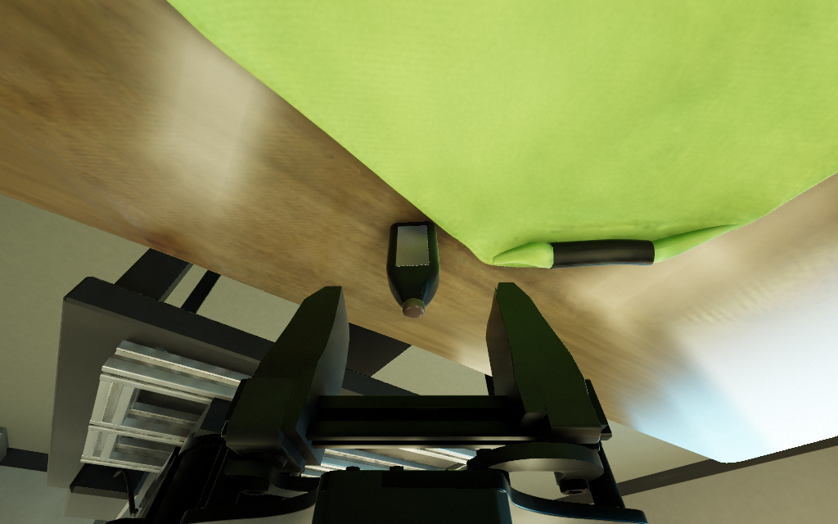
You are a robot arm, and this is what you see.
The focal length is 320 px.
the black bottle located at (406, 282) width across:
2.1 cm
